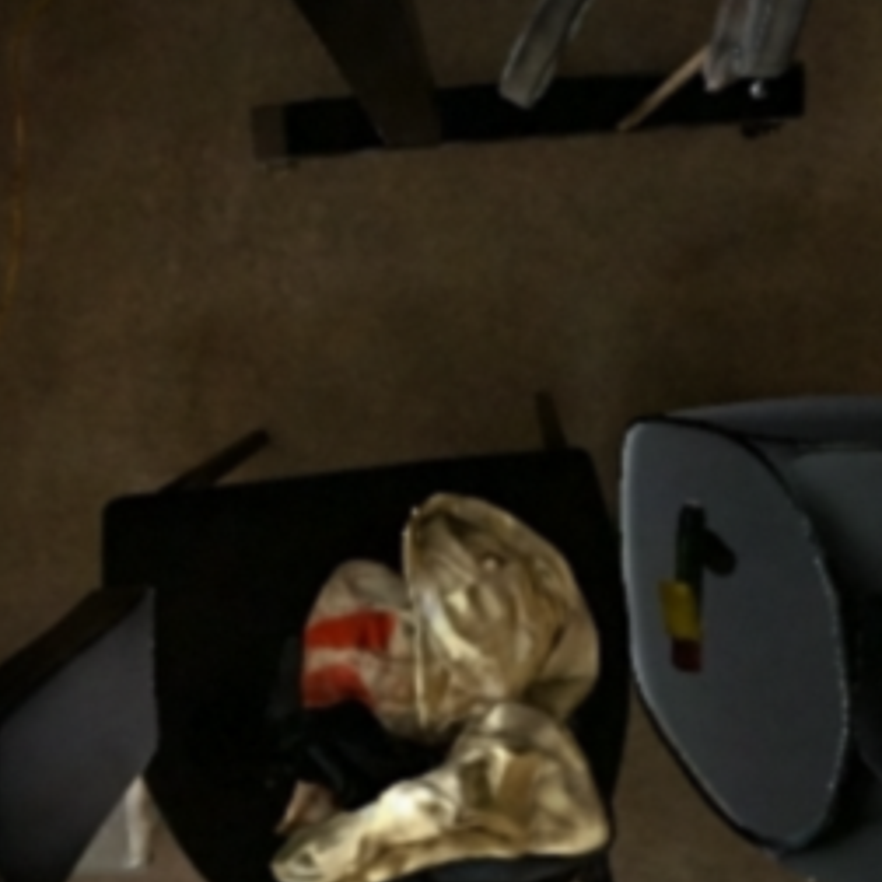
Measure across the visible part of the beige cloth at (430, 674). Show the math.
Physical size: about 25.2 cm
Edge pixels: (421, 504), (441, 860)
Size in pixels = sqrt((441 - 421)^2 + (860 - 504)^2) = 357 px
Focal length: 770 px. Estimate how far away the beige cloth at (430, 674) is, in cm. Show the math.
Distance = focal length * physical size / size in pixels = 770 * 25.2 / 357 = 54.4 cm
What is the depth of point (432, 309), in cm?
111.3
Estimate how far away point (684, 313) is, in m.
1.085
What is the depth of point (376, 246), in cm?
110.8
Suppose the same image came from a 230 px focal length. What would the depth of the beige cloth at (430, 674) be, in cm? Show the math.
Distance = focal length * physical size / size in pixels = 230 * 25.2 / 357 = 16.2 cm
